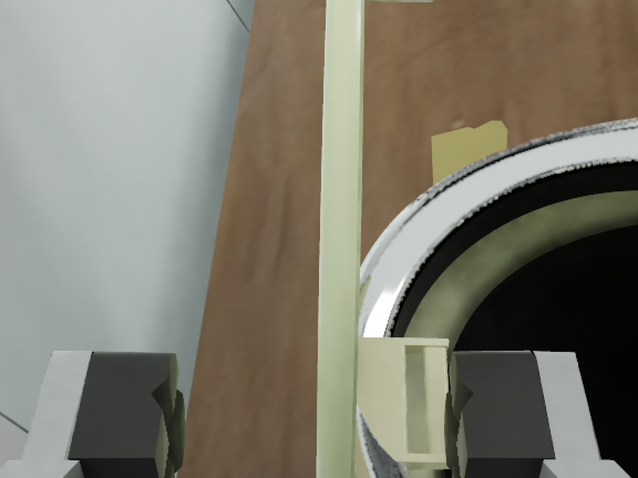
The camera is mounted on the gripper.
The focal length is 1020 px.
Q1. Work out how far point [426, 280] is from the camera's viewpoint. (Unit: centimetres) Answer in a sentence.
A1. Relative to the camera, point [426, 280] sits at a depth of 20.3 cm.

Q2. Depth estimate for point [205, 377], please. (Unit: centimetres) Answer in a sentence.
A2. From where the picture was taken, point [205, 377] is about 43.7 cm away.

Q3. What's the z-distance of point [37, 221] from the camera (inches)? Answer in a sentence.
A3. Point [37, 221] lies at roughly 18.6 in from the camera.

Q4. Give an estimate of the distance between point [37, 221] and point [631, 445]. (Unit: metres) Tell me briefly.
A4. Straight-line distance, point [37, 221] to point [631, 445]: 0.293 m.

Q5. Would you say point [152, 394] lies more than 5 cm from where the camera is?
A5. Yes.

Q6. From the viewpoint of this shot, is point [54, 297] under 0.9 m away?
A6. Yes.

